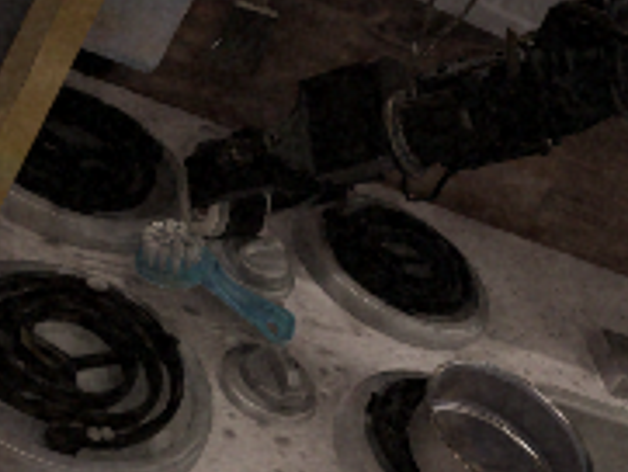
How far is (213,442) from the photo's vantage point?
0.591m

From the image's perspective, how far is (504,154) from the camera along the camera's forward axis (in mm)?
554

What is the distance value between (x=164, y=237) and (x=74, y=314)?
0.083 metres

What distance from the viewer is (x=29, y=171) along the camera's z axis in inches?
25.85

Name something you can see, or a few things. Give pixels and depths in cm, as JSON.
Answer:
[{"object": "light blue brush", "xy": [171, 255], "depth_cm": 64.6}, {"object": "silver metal pot", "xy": [477, 452], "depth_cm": 64.2}, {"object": "stove knob", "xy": [272, 262], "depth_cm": 70.6}]

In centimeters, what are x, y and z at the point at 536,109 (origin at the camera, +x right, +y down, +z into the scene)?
(9.2, -5.3, 52.2)

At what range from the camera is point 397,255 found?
2.572 ft

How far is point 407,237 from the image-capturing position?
0.797 m

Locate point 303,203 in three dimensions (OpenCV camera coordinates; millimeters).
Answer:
(-4, -16, 630)

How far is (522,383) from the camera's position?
0.660 meters

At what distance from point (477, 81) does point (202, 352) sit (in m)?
0.192

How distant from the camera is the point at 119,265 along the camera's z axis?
2.172 feet

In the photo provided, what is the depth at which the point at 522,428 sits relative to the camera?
668mm

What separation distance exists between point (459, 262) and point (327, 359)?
0.510 ft
